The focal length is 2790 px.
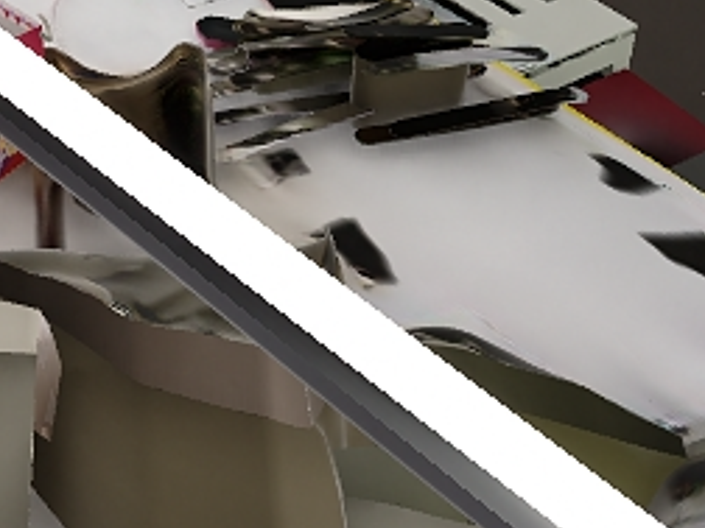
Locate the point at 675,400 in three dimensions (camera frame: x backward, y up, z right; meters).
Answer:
(-3.284, -0.159, 0.376)

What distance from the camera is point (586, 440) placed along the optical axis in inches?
119.29

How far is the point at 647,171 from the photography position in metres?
3.657

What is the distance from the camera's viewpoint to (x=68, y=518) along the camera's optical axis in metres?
3.004

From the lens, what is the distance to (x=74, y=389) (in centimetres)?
296.3

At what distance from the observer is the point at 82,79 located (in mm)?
3507

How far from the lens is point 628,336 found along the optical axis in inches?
132.82

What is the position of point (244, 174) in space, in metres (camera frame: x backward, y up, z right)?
(-3.577, 0.115, -0.138)

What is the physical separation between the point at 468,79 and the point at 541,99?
0.128m

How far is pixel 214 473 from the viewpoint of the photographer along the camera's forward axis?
110.57 inches

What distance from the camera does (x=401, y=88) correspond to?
11.991 feet

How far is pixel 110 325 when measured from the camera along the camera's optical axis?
9.563 ft

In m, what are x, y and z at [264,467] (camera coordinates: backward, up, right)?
(-2.785, -0.203, -0.088)
